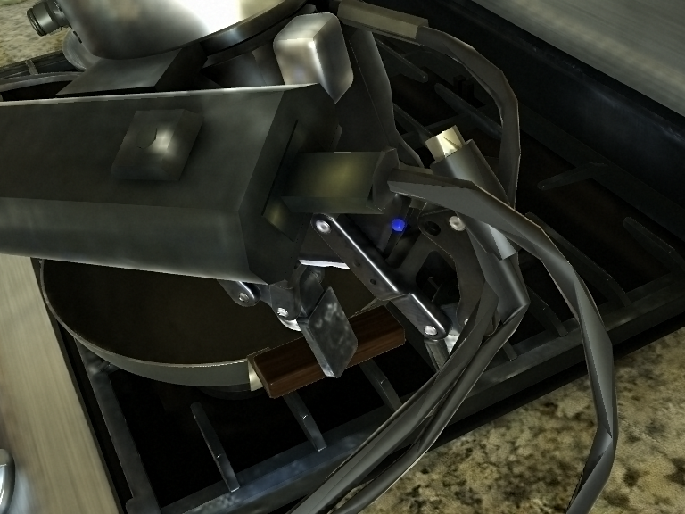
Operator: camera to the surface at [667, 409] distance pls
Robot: Around 22 inches.
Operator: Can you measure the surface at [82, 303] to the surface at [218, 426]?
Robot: Around 5 inches, point to point.
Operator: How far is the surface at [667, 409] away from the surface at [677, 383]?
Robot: Around 1 inch, point to point.
